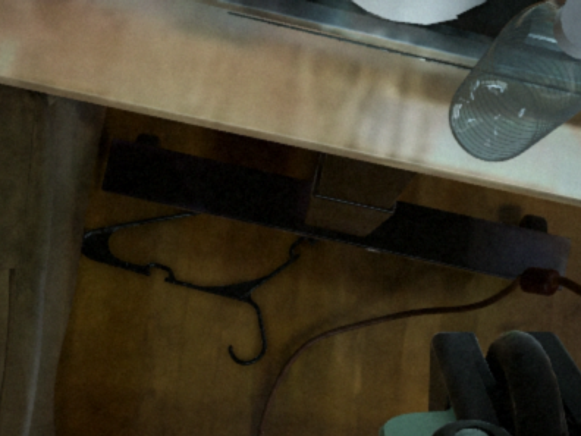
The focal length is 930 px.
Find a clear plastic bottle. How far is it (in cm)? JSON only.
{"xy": [531, 63], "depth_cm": 45.9}
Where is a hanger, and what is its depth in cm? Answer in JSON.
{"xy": [100, 254], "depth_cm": 133.3}
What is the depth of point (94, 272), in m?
1.336
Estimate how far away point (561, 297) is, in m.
1.361
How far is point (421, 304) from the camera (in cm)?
135.2
